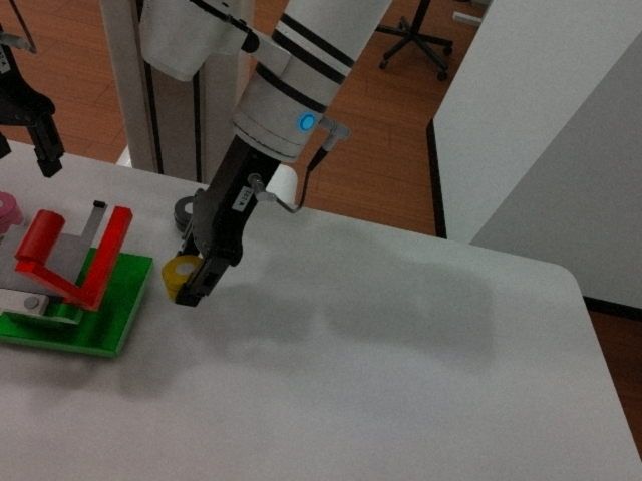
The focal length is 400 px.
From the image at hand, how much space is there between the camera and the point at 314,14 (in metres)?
0.244

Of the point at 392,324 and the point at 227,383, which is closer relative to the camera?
the point at 227,383

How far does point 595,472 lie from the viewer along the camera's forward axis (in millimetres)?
385

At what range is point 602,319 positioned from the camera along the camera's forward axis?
150.7 centimetres

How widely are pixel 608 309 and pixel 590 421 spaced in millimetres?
1342

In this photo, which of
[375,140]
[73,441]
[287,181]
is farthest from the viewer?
[375,140]

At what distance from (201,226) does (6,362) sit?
202mm

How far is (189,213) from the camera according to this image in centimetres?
43.8

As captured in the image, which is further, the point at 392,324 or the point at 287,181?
the point at 287,181

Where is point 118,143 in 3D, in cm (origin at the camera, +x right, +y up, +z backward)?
(-77.1, 36.9, -154.0)

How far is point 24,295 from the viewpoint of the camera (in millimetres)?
289

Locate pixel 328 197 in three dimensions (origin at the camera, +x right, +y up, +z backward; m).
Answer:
(0.030, 0.169, -1.598)

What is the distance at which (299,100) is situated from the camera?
26.5 centimetres

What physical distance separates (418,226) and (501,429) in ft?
4.112

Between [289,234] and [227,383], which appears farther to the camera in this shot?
[289,234]

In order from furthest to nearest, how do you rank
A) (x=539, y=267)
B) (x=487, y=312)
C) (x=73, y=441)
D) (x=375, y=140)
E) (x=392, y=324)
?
1. (x=375, y=140)
2. (x=539, y=267)
3. (x=487, y=312)
4. (x=392, y=324)
5. (x=73, y=441)

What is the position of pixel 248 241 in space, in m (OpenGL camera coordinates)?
(-0.084, -0.001, -0.467)

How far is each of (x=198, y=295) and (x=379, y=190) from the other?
142.9 centimetres

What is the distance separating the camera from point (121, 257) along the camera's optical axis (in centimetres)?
40.0

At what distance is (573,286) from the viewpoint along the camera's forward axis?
20.96 inches

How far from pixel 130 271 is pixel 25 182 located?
18.4cm

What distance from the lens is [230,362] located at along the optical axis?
0.377 meters

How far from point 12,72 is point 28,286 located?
177mm
